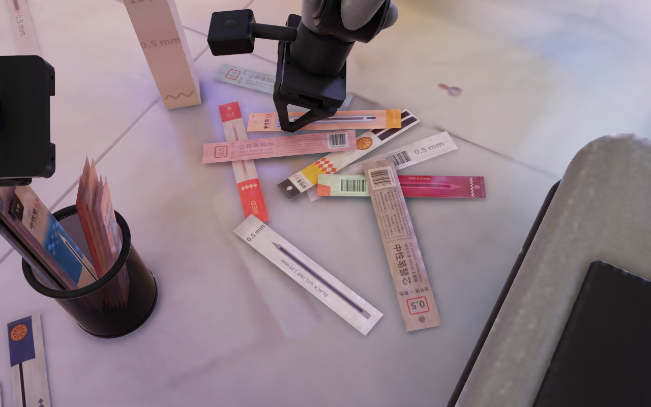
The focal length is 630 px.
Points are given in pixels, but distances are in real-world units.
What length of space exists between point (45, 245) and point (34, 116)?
19.5 cm

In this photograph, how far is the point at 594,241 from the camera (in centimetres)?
41.0

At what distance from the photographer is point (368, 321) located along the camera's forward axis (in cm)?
58.7

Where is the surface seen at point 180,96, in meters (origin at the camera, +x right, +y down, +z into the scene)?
(-0.169, -0.124, 0.738)

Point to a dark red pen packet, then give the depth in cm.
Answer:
[440,190], 66.0 cm

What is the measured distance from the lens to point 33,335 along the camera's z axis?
60.0cm

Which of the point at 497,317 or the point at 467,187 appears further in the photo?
the point at 467,187

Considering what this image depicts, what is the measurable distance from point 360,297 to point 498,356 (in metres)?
0.23

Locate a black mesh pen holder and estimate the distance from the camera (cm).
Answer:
[132,289], 56.2 cm

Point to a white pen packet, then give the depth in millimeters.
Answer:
(274, 245), 634 millimeters

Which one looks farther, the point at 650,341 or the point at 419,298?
the point at 419,298

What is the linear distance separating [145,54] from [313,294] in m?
0.32

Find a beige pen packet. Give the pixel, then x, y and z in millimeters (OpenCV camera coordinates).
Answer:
(417, 303), at (86, 94, 593)

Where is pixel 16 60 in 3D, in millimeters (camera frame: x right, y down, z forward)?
(-165, -76, 337)

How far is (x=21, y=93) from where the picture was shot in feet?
1.10

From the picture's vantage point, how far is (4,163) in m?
0.33

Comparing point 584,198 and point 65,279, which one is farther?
point 65,279

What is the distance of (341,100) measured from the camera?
24.58 inches

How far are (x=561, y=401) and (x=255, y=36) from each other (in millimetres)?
429

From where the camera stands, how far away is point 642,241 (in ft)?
1.34

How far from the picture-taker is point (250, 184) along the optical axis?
0.68m
